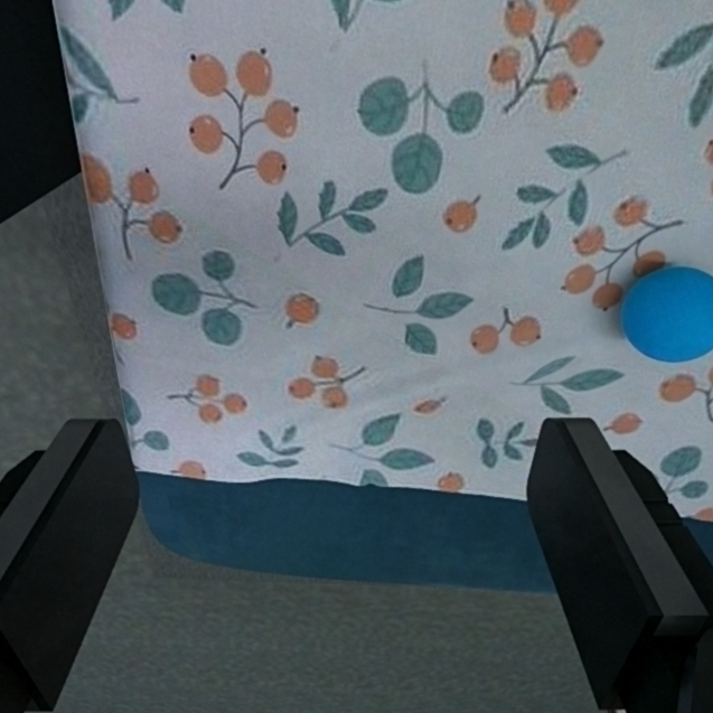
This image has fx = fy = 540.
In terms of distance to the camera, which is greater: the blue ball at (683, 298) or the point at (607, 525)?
It's the blue ball at (683, 298).
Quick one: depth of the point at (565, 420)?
Roughly 8.8 cm from the viewpoint.
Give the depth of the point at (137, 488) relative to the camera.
It's about 9.9 cm away.
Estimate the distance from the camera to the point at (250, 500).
It's roughly 51.8 cm from the lens.
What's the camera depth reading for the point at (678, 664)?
I'd say 5.9 cm.
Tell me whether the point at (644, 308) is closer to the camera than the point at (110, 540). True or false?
false
